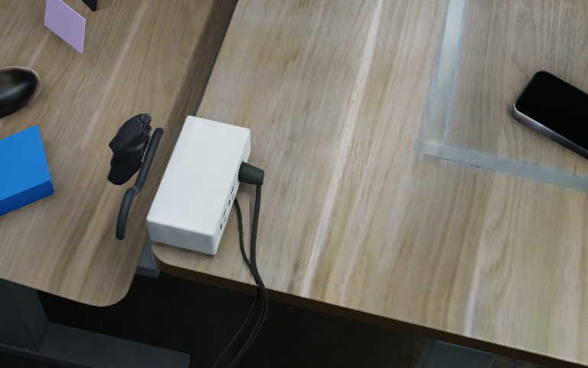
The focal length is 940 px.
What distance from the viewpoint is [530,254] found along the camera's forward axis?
1004 millimetres

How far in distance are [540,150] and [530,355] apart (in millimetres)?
252

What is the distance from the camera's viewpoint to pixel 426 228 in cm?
101.6

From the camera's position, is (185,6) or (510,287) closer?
(510,287)

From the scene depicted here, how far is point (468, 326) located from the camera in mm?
954

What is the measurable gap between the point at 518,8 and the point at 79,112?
0.580 meters

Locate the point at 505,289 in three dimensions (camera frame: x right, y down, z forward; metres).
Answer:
(0.220, 0.109, 0.980)

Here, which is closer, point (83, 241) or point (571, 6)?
point (83, 241)

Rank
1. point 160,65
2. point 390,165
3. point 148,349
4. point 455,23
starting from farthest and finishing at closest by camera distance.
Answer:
1. point 148,349
2. point 160,65
3. point 455,23
4. point 390,165

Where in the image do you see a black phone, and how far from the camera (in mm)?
[568, 107], 1099 mm

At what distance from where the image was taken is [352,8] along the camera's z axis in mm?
1190

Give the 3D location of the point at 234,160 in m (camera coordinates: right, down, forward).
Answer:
(-0.062, -0.025, 0.995)

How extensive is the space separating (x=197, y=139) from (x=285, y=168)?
10.8cm

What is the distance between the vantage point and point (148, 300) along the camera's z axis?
6.274 feet

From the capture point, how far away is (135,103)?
1.237 meters

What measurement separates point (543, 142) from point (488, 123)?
0.065 meters

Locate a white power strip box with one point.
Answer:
[193, 173]

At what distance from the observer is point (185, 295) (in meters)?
1.922

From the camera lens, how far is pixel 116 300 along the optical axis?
1080 mm
